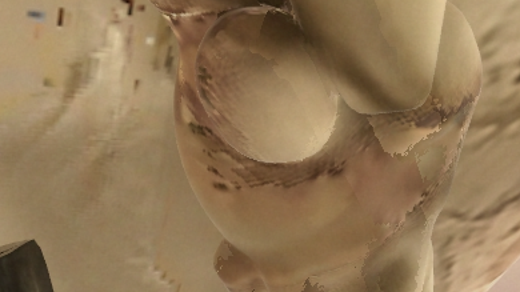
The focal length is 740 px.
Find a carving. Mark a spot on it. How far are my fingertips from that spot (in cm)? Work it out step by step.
Where the fingertips would meet: at (351, 283), depth ≈ 10.3 cm
Carving: at (323, 200), depth ≈ 14.4 cm
Ahead = object depth - fingertip depth = 14.4 - 10.3 = 4.1 cm
Right of the fingertips ≈ -0.6 cm
Down from the fingertips ≈ -1.4 cm
Distance = √(ahead² + right² + down²) = √(4.1² + (-0.6)² + (-1.4)²) = 4.4 cm
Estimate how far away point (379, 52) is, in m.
0.115
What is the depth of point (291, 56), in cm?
11.6
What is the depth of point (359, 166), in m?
0.144
